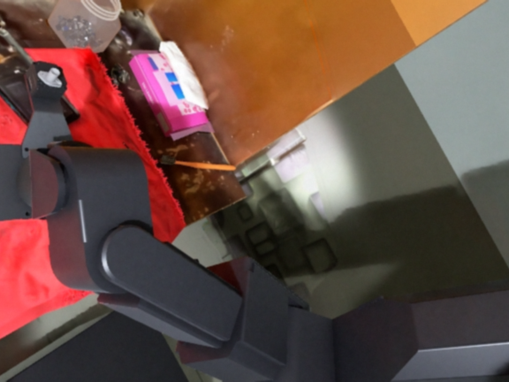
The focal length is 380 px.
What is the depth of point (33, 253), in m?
0.450
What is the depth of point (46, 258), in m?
0.456
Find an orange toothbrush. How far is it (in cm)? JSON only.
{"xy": [166, 158], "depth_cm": 66.9}
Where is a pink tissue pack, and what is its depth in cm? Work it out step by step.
Position in the image: (154, 77)
Edges: (152, 50), (193, 132)
Span in pixels = sqrt((193 - 152)**2 + (132 - 50)**2) = 92 px
True span ~ 18.4 cm
Distance from the camera = focal length * true span / span in pixels = 380 * 18.4 / 92 = 76.0 cm
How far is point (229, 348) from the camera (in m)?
0.341
